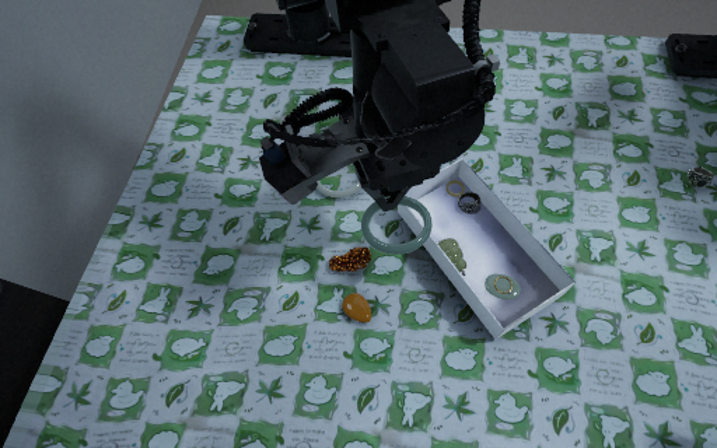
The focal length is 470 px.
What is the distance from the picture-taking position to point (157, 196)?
0.61 metres

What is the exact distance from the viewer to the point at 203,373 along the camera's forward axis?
1.667 feet

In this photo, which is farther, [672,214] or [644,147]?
[644,147]

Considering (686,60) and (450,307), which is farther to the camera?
(686,60)

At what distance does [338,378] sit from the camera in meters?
0.50

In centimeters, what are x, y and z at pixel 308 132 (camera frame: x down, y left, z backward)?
(-12.7, 6.9, -65.2)

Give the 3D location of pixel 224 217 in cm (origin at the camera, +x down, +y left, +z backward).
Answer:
(-0.8, 16.9, -59.5)

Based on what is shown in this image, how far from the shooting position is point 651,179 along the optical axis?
591 millimetres

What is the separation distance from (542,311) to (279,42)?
0.53 meters

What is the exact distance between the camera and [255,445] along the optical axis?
473 millimetres

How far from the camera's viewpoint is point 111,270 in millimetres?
568

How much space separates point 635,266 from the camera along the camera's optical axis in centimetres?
54.0

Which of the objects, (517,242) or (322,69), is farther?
(322,69)

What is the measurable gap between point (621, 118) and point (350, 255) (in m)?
0.41

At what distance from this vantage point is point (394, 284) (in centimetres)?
54.4

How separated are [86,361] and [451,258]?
42.2 cm

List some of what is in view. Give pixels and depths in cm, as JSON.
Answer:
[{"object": "green jade bangle", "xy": [408, 248], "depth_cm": 45.4}, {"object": "pale green oval jewelry", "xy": [502, 283], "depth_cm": 52.5}, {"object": "pale jade bangle", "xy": [335, 193], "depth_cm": 59.0}, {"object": "brown beaded jewelry", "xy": [359, 254], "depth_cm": 54.8}, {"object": "orange amber pendant", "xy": [359, 310], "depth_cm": 52.0}, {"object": "white open box", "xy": [527, 258], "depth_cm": 54.3}]

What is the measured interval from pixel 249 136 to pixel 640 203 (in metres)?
0.51
